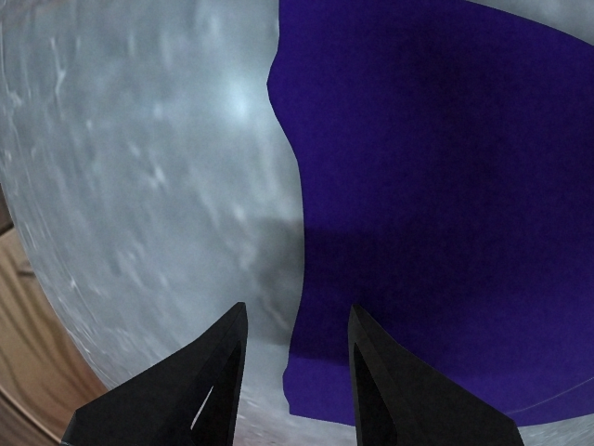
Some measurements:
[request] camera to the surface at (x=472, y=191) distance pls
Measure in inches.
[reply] 3.0 inches.
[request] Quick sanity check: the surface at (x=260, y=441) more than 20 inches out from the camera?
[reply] No.
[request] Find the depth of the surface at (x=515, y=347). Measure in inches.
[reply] 3.8 inches.
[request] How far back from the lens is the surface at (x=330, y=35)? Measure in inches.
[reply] 2.7 inches.
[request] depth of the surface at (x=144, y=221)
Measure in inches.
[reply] 4.9 inches.
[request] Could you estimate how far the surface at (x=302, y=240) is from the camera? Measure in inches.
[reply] 4.2 inches.
